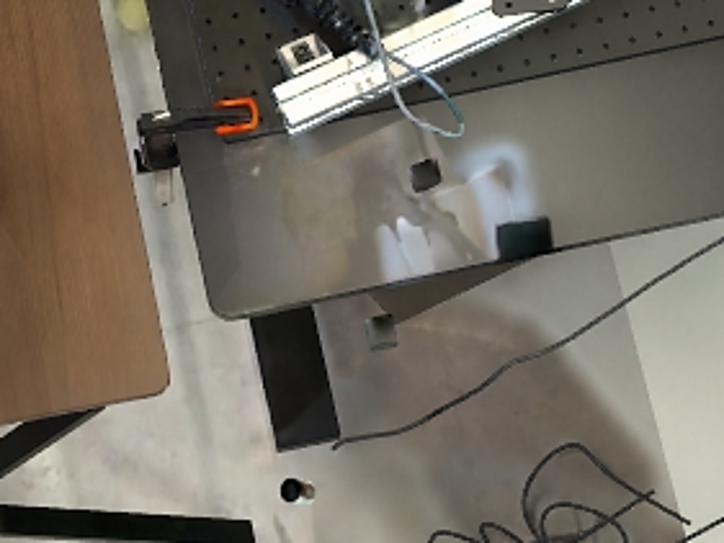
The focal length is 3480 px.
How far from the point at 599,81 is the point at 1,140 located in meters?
0.550

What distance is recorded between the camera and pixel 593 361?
12.741 feet

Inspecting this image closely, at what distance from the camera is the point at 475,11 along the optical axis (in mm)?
3140

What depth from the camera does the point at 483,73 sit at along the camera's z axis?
3.166 metres

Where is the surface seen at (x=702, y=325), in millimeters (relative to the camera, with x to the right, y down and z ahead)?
(382, 61, 3898)

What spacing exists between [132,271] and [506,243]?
33.9cm

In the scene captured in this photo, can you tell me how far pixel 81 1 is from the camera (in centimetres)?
321.9

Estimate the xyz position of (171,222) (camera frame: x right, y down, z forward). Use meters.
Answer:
(-0.214, -0.055, 3.908)

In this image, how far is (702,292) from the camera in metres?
3.908

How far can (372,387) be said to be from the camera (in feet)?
12.689

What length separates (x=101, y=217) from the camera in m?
3.168

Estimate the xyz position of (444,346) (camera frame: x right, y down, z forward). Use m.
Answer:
(0.092, 0.083, 3.882)

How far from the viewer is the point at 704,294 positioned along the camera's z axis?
3.908 m

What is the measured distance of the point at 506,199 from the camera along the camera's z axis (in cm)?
314.9

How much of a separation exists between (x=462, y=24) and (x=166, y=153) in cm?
29.8

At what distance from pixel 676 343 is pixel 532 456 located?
0.209m

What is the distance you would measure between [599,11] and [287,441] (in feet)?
2.600
